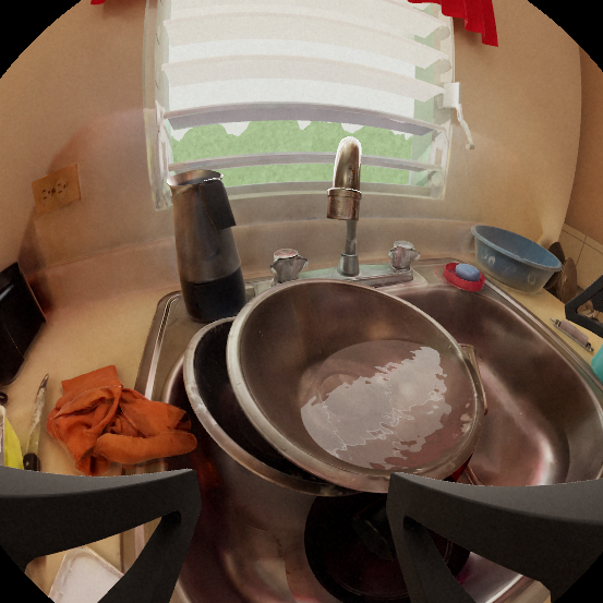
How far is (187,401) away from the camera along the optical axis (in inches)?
11.36

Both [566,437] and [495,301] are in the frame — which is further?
[495,301]

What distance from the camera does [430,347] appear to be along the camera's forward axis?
0.319 meters

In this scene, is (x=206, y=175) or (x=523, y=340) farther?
(x=523, y=340)

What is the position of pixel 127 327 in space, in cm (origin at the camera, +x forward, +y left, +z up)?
(33.9, 26.5, -3.7)

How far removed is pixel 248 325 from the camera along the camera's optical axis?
10.20 inches

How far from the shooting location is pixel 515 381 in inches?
14.27

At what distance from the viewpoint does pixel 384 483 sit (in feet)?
0.470

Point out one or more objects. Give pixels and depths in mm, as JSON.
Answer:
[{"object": "tap knob", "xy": [282, 258], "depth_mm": 374}, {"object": "knife", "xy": [41, 394], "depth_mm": 202}, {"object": "large steel bowl", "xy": [340, 353], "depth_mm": 344}, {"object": "chrome tap spout", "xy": [345, 188], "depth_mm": 166}, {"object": "metallic coffee pot", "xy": [203, 230], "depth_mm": 291}, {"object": "orange cloth", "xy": [80, 422], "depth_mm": 165}]

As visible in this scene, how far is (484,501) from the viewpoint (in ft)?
0.080

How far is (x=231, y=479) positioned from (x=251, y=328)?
216mm

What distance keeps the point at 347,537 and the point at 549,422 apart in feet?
1.252

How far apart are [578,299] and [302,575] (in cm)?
40.6

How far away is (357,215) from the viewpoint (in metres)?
0.172

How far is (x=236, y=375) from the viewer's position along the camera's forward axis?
7.84 inches

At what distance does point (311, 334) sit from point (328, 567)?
295 mm

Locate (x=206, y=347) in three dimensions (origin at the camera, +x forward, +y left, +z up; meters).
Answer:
(0.268, 0.102, -0.049)

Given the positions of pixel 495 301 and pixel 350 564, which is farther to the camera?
pixel 495 301
